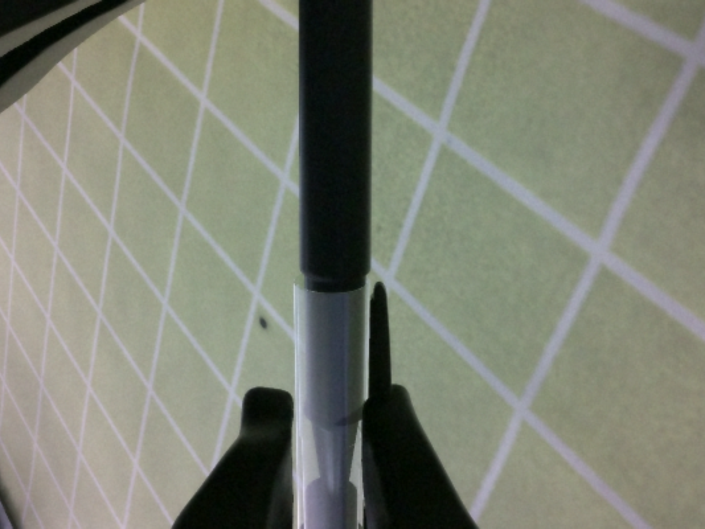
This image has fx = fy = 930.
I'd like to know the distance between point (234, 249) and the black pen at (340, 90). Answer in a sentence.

The distance of point (234, 249) from the black pen at (340, 90) is about 17.2 cm.

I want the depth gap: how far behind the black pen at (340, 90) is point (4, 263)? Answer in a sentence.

The offset in depth of point (4, 263) relative to the black pen at (340, 90) is 34.8 cm.

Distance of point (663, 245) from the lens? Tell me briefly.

The depth at point (663, 245) is 16.3 cm.

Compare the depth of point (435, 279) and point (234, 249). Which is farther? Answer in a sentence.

Of point (435, 279) and point (234, 249), the one sitting further away is point (234, 249).

